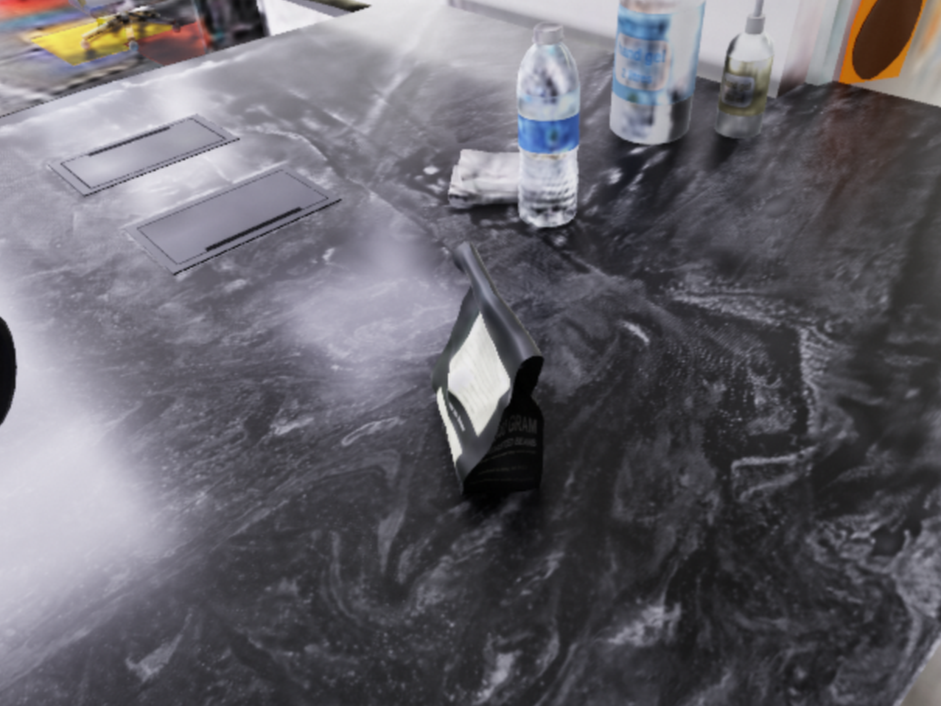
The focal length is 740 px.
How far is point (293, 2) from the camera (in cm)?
168.7
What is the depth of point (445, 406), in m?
0.57
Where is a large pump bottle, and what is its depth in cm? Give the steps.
Position in the image: (641, 50)
Edge pixels: (617, 18), (702, 29)
Size in the image = √((702 - 617)² + (29 - 18)²) = 86 px
Actual size ≈ 10.1 cm
Depth = focal length · actual size / size in the image = 740 · 10.1 / 86 = 86.9 cm
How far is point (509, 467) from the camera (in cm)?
53.5
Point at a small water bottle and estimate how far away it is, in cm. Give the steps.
Position in the image: (557, 192)
Edge pixels: (548, 45), (548, 227)
Size in the image = 227 - 45 = 182 px
Actual size ≈ 18.9 cm
Depth = focal length · actual size / size in the image = 740 · 18.9 / 182 = 76.8 cm
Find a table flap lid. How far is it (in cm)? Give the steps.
Position in the image: (224, 209)
Edge pixels: (157, 246), (306, 185)
Size in the image = √((306 - 157)² + (246 - 185)²) = 161 px
Actual size ≈ 19.6 cm
Depth = focal length · actual size / size in the image = 740 · 19.6 / 161 = 90.1 cm
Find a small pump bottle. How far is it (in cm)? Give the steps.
Position in the image: (734, 98)
Edge pixels: (726, 53), (772, 58)
Size in the image = √((772 - 726)² + (58 - 53)²) = 46 px
Actual size ≈ 5.4 cm
Depth = focal length · actual size / size in the image = 740 · 5.4 / 46 = 86.9 cm
